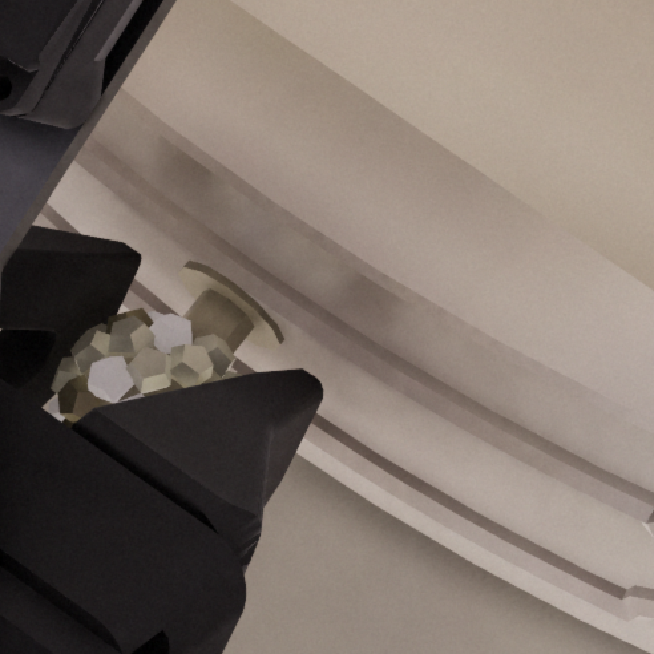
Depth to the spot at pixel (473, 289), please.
From the lens, the spot at pixel (473, 289) is about 501 mm away.

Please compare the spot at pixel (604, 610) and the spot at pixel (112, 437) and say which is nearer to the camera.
Out of the spot at pixel (604, 610) and the spot at pixel (112, 437), closest to the camera is the spot at pixel (112, 437).

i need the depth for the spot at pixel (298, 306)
The range from the camera to the spot at pixel (298, 306) is 522 mm.

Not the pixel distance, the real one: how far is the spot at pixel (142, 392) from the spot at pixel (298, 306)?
The spot at pixel (298, 306) lies at a distance from the spot at pixel (142, 392) of about 20 mm.

